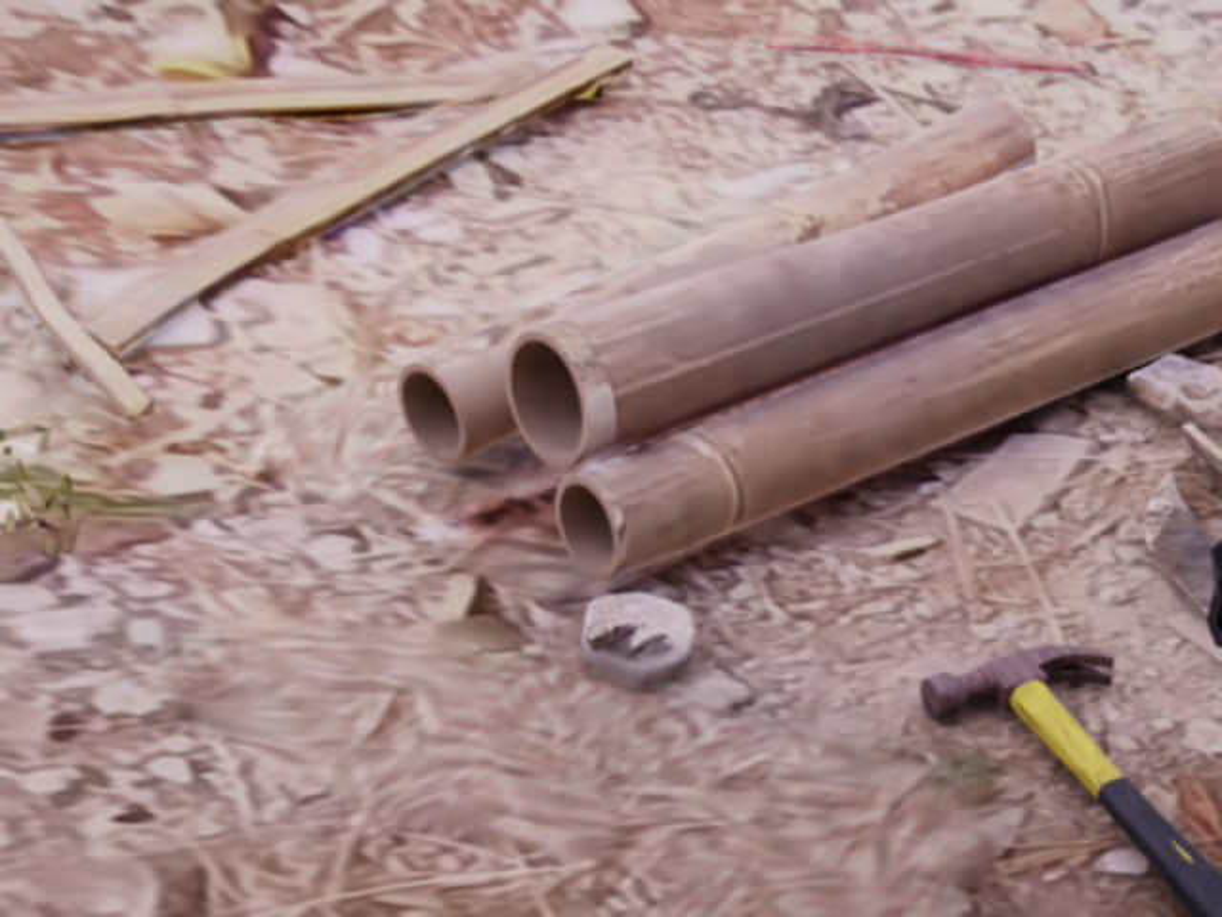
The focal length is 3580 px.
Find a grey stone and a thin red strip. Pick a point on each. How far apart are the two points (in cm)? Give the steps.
Grey stone: at (638, 652), depth ≈ 204.5 cm
Thin red strip: at (907, 48), depth ≈ 270.1 cm
Offset across the image ≈ 46.8 cm
Depth offset = 270.1 - 204.5 = 65.6 cm
Straight-line distance = √(offset across the image² + depth offset²) = √(46.8² + 65.6²) = 80.6 cm
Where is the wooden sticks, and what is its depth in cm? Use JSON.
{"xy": [111, 329], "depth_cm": 234.5}
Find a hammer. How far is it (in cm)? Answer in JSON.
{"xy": [1173, 854], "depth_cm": 189.0}
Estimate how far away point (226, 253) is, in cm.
243.9
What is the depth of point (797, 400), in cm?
215.0
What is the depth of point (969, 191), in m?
2.271
